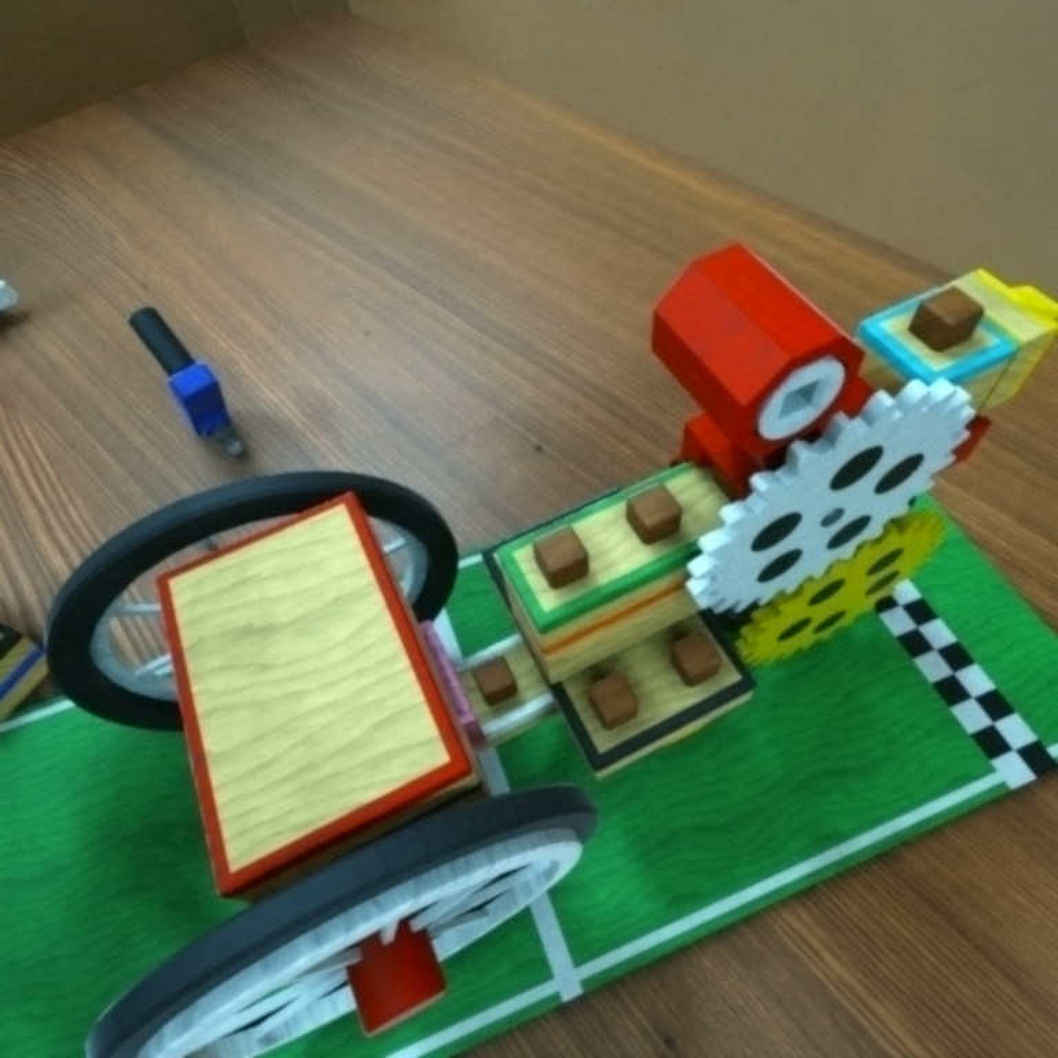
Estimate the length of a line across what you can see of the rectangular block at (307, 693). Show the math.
Real span ≈ 6.4 cm
Edge pixels: (188, 745), (422, 644)
Span in pixels = √((422 − 188)² + (745 − 644)²) = 255 px
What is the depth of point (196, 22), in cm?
70.8
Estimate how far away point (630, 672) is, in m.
0.24
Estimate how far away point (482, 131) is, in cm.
62.0
